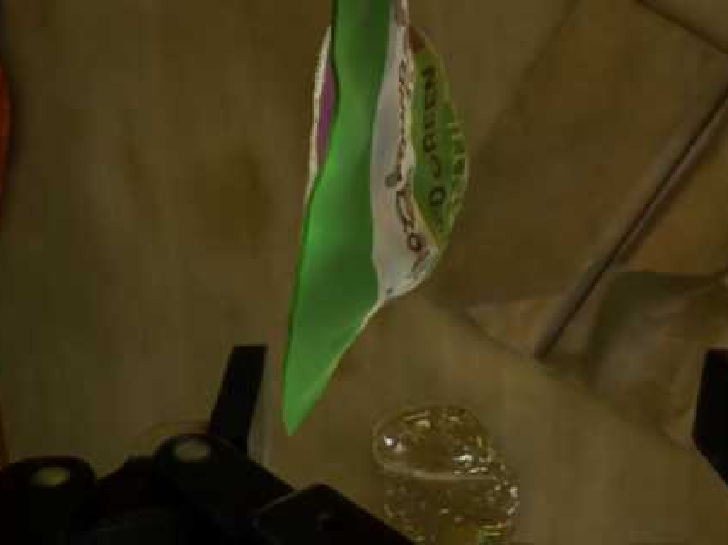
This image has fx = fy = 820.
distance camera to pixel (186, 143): 41 cm
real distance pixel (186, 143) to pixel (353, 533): 34 cm
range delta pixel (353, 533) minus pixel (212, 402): -35 cm
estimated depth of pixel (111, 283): 43 cm
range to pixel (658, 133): 38 cm
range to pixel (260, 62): 40 cm
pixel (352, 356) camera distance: 42 cm
